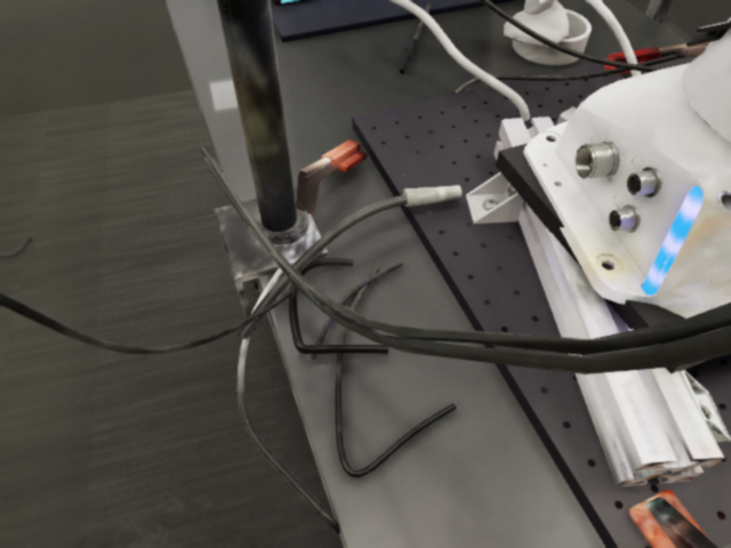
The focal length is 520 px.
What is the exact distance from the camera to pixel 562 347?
5.86 inches

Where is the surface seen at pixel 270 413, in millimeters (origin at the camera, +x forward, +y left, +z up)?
(1188, 216, -317)

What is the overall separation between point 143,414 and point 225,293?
1.193 ft

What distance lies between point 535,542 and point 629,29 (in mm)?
656

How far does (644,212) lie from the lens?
1.031ft

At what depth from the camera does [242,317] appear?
1.349m

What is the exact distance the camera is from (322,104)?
0.571 metres

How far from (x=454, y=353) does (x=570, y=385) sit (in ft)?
0.598

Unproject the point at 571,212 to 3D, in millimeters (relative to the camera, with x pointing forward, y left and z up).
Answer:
(363, -143, 42)

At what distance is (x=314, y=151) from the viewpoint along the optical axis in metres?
0.520

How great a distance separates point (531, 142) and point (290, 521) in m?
0.916

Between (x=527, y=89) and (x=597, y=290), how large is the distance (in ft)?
1.043

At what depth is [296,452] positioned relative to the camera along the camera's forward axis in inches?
44.60

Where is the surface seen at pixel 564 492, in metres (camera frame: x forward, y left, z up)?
(0.317, -0.121, -0.132)

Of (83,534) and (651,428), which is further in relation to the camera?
(83,534)

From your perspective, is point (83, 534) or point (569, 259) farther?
point (83, 534)

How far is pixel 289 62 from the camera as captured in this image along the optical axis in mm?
626

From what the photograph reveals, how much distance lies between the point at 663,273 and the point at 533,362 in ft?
0.643

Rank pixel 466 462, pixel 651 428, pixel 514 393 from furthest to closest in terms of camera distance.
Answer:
1. pixel 514 393
2. pixel 466 462
3. pixel 651 428

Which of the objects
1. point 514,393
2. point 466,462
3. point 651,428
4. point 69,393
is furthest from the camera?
point 69,393

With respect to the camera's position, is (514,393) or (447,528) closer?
(447,528)

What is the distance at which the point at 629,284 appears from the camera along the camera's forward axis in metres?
0.323

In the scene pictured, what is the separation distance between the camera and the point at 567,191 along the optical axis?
37.7 centimetres
